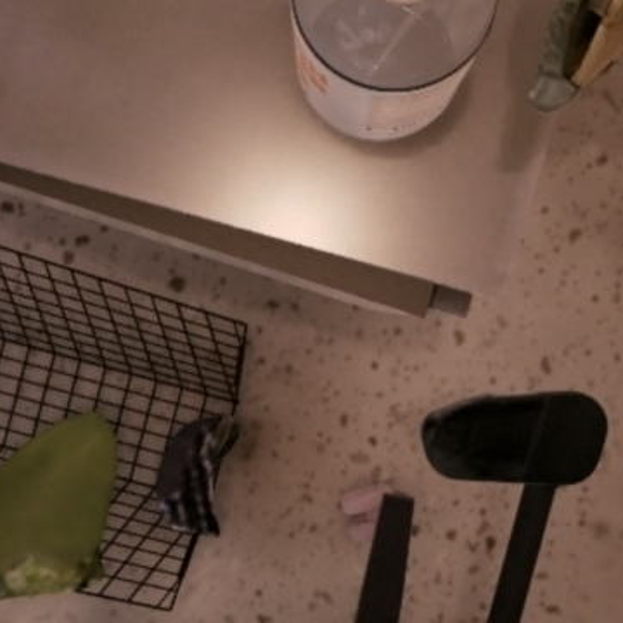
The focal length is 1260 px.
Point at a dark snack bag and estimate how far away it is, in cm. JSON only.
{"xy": [184, 473], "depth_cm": 137.3}
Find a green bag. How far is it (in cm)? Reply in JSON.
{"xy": [35, 549], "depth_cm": 132.0}
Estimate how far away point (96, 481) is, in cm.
136.8
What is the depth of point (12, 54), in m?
0.536
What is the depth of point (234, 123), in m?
0.533
